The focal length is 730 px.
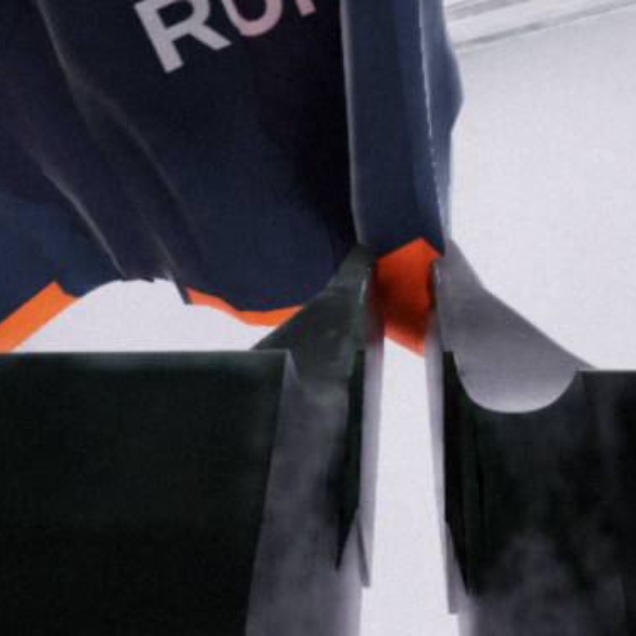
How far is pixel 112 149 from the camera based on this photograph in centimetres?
18.7

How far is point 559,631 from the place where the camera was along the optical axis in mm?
39

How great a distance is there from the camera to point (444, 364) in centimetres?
7.8

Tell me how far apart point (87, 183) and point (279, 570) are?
0.646 ft

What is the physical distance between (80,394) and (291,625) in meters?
0.02

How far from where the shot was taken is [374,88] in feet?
0.40

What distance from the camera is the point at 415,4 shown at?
0.12m

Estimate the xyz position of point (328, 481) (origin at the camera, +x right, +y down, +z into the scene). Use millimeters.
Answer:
(1, 15, 68)

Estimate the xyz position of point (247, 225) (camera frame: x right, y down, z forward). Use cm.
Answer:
(-1.7, -2.4, 18.7)

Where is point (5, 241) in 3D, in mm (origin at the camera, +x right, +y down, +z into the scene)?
(-103, -27, 255)

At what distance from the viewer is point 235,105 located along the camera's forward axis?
0.558ft

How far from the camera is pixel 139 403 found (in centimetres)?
3.4

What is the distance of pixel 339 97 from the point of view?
0.17m

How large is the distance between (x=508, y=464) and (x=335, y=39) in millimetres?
132

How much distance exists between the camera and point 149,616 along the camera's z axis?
30mm
